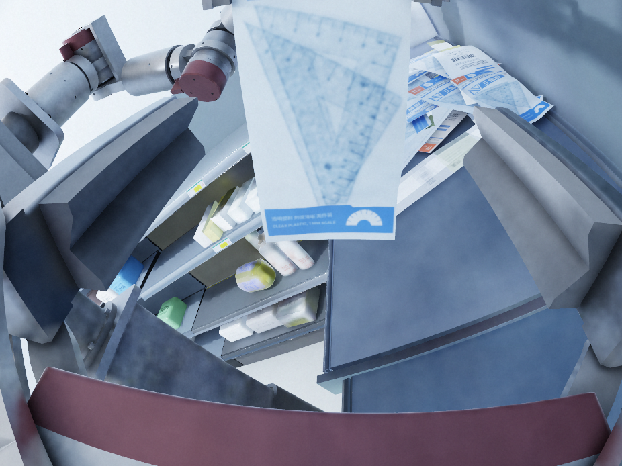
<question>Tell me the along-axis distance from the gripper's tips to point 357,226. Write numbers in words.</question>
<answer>Two inches.</answer>
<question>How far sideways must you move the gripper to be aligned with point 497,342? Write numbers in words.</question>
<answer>Five inches right.</answer>
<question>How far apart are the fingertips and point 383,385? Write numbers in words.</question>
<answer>Nine inches.</answer>
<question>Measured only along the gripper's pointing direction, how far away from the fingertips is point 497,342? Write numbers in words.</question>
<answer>One inch.</answer>
